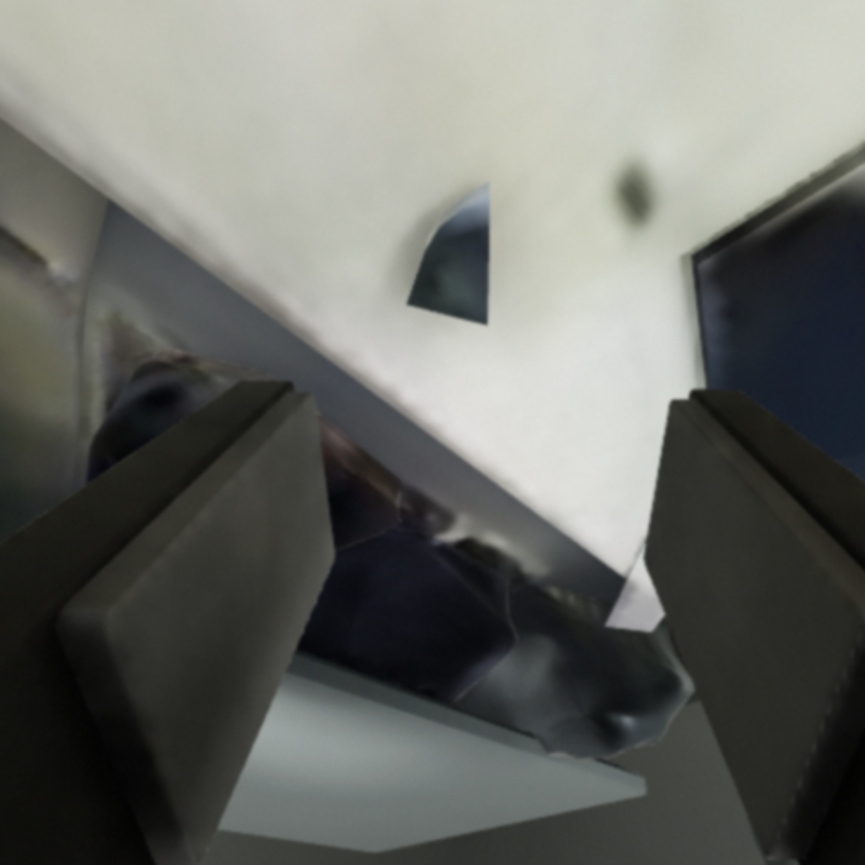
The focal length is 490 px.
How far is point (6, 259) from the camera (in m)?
0.455
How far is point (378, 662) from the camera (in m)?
0.721
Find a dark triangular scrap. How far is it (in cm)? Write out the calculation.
Pixel: (462, 237)
Edges: (446, 314), (478, 187)
Span in the image = sqrt((478 - 446)**2 + (314 - 187)**2) = 131 px
Real span ~ 2.7 cm
Depth = focal length * real span / span in the image = 490 * 2.7 / 131 = 10.1 cm
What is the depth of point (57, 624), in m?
0.029
